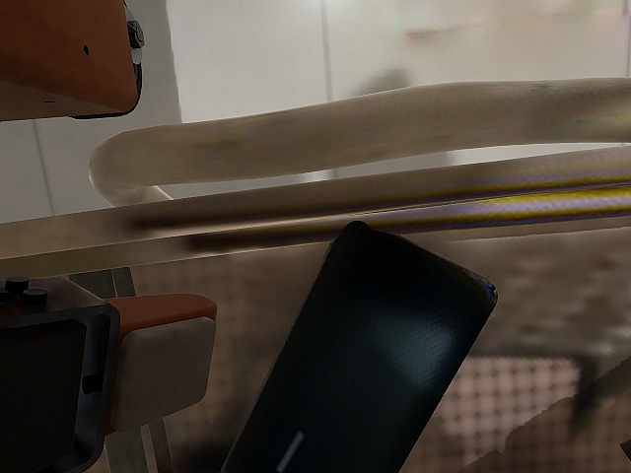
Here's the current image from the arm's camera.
- larger camera distance the point at (89, 34) or the point at (356, 413): the point at (89, 34)
- the black phone near (409, 345) depth from viewpoint: 14.9 cm
- depth of the point at (30, 302): 7.1 cm
- nearer the camera, the point at (71, 103) or the point at (307, 371): the point at (307, 371)
- Euclidean the black phone near (409, 345)–the point at (89, 34): 21.3 cm
- the point at (373, 330) observed depth: 14.8 cm
- the point at (434, 370) depth value: 15.1 cm
- est. distance the point at (30, 302) to the point at (373, 330): 10.8 cm
